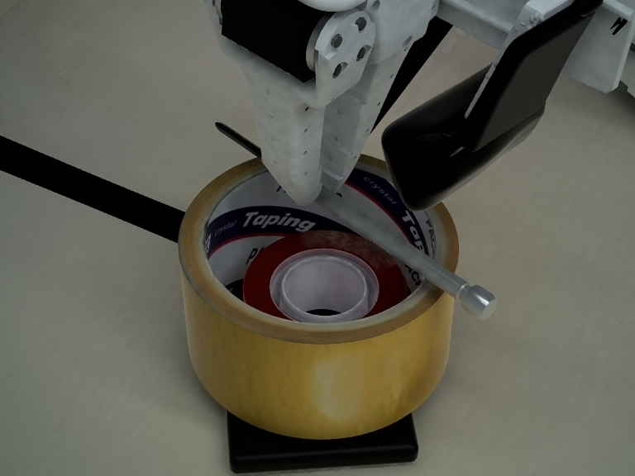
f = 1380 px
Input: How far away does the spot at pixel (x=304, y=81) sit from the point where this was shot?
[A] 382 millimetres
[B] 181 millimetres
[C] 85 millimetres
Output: A
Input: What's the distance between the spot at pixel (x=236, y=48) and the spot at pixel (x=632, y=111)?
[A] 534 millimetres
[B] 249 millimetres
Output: B
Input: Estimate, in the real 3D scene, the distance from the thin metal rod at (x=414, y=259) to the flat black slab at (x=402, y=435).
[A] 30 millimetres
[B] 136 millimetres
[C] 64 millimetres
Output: C
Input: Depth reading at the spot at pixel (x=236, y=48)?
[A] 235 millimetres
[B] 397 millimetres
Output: B
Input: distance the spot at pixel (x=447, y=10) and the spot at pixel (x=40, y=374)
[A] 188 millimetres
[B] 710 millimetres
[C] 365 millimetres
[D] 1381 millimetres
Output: A
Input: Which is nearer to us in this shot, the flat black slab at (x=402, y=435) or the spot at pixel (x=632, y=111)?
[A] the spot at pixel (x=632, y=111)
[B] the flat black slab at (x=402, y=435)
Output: B
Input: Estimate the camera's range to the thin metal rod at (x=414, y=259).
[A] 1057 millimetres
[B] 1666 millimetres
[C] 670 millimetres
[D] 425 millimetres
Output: D
